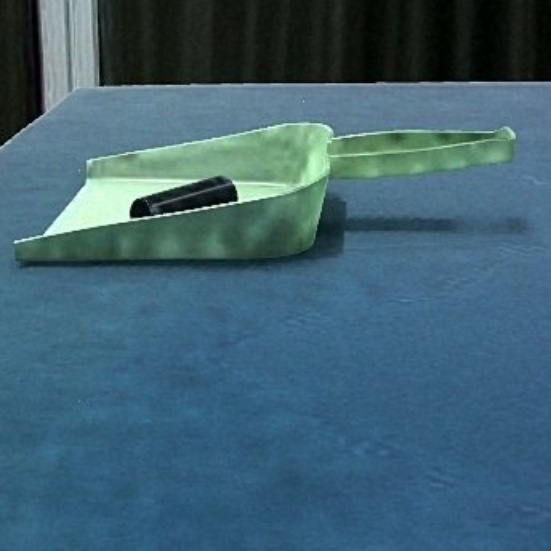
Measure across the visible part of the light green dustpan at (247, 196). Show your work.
Actual size ≈ 18.0 cm
Edge pixels: (43, 234), (513, 148)
Size in the image = √((513 - 43)² + (234 - 148)²) = 478 px
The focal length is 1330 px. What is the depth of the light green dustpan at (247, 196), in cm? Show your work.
Distance = focal length · actual size / size in the image = 1330 · 18.0 / 478 = 50.1 cm
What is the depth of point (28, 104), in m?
1.054
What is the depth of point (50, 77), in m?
1.040
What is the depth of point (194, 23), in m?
1.045
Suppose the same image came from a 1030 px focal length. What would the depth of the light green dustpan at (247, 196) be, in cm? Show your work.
Distance = focal length · actual size / size in the image = 1030 · 18.0 / 478 = 38.8 cm
